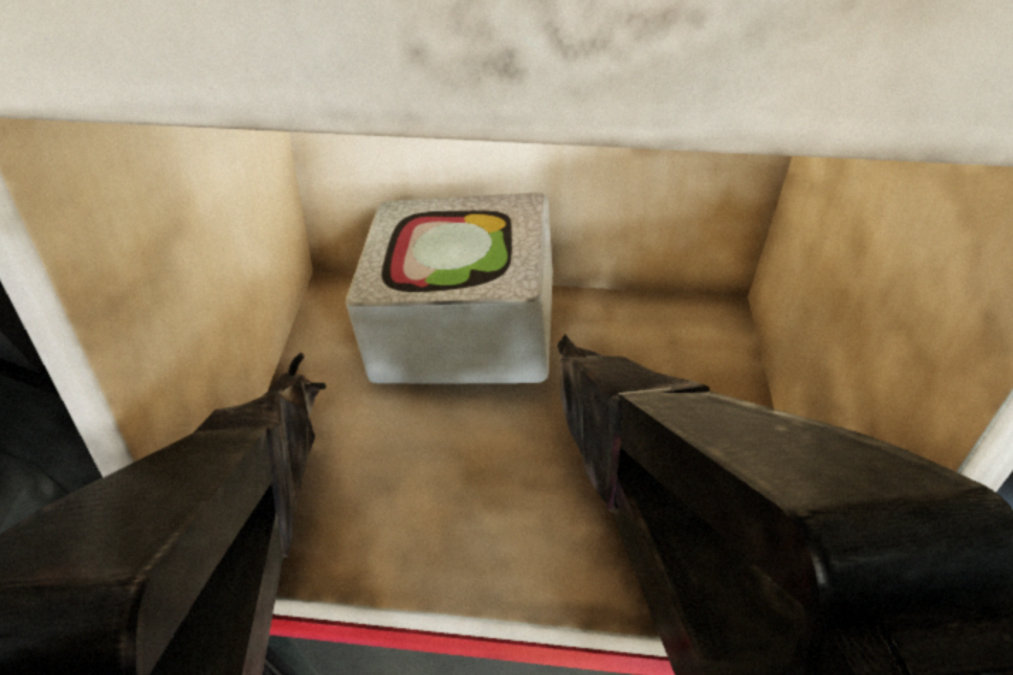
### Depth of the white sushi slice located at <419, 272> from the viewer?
156 millimeters

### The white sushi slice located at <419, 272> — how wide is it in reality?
39 millimeters

